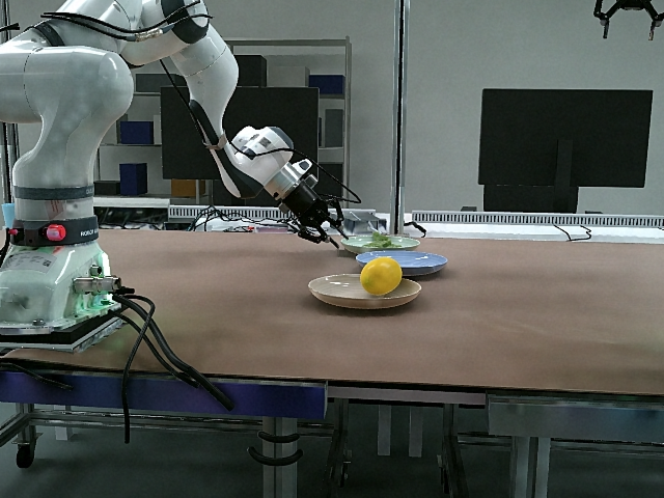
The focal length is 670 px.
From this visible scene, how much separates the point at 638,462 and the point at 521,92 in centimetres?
132.0

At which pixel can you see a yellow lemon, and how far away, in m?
(380, 270), 1.190 m

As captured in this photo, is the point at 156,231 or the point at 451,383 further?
the point at 156,231

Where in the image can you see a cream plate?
[340, 288]

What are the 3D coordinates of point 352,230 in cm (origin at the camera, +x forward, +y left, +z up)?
(203.8, -6.1, 5.5)

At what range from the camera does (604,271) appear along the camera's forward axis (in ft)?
4.90

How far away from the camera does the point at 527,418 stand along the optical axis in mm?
782

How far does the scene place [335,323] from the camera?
1050 mm

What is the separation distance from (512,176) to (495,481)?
108.0cm

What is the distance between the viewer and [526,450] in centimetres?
83.1

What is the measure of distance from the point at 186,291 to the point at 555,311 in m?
0.66

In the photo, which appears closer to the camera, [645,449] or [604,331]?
[604,331]

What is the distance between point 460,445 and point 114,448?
1134 mm

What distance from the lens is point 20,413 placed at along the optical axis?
2072 millimetres

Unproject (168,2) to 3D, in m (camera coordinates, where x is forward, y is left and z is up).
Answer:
(1.173, 0.285, 0.430)

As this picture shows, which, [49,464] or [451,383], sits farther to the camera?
[49,464]

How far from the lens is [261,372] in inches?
32.48

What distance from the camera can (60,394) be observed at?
2.742ft

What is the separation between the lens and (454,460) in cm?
182.9
